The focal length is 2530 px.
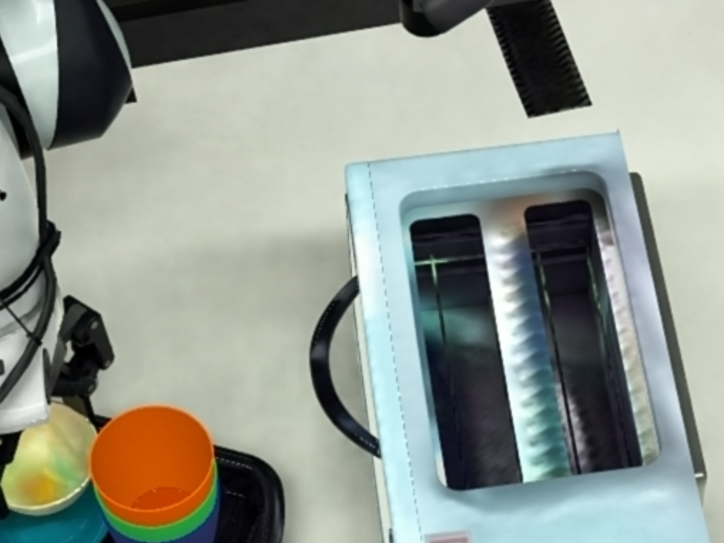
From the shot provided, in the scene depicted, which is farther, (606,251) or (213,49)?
(213,49)

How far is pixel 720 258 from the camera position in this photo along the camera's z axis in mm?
1795

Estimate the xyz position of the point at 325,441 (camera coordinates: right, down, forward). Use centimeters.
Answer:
(-2.5, 11.5, 171.8)

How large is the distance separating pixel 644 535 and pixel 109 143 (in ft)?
2.028

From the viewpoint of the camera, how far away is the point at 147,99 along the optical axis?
190.2cm

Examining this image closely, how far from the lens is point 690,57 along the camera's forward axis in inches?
75.05

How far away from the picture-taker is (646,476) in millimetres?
1452

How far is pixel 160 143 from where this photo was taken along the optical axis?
73.89 inches

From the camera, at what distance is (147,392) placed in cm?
174.7

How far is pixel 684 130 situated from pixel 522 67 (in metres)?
0.134

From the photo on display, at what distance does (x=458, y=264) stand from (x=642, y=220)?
149 mm

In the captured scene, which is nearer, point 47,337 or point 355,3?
point 47,337

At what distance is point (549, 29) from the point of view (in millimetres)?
1928

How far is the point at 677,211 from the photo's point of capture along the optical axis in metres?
1.821

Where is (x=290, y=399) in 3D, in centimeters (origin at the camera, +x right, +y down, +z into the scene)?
(-4.9, 8.8, 173.9)

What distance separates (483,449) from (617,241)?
0.186m

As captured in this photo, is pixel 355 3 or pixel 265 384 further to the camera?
pixel 355 3
